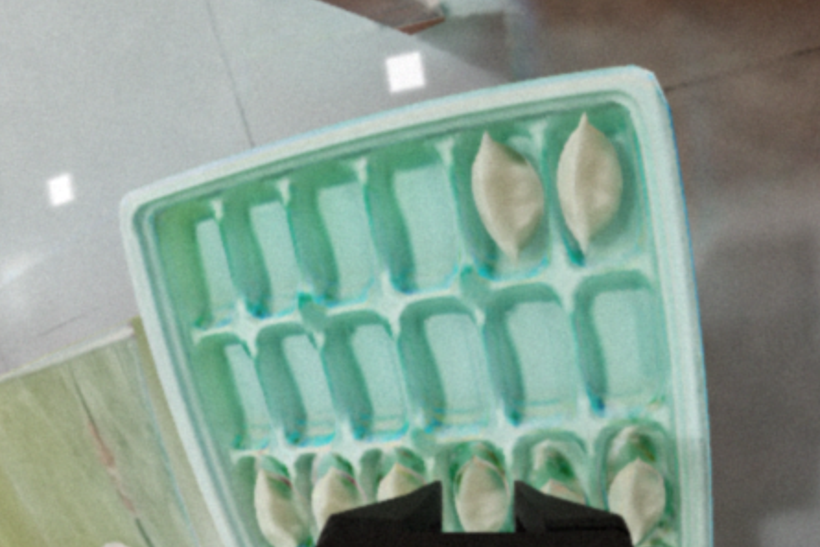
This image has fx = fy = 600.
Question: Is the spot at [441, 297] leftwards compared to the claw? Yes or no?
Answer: yes

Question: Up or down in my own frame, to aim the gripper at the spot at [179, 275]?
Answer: up

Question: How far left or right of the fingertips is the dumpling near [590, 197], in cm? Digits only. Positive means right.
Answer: 4.0

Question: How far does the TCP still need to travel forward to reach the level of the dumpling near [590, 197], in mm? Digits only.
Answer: 26

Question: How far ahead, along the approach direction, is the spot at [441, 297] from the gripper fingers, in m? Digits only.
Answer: 0.048

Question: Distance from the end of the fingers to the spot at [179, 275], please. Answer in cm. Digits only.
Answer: 17.3

